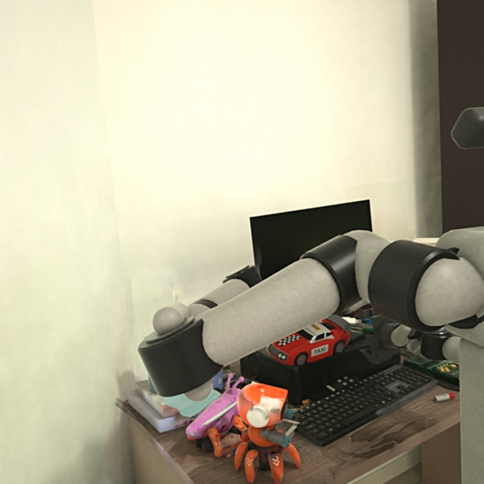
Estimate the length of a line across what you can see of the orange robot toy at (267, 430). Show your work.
Real size ≈ 17.2 cm
Endpoints: (267, 471), (269, 385)
Size in pixels = √((269 − 267)² + (471 − 385)²) = 86 px
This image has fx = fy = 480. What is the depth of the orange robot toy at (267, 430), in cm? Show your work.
Distance = focal length × real size ÷ size in pixels = 480 × 17.2 ÷ 86 = 96.0 cm
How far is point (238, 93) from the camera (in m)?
1.517
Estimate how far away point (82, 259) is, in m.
1.136
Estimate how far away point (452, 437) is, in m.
1.842
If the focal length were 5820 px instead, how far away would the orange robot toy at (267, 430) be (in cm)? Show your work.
Distance = focal length × real size ÷ size in pixels = 5820 × 17.2 ÷ 86 = 1164.0 cm
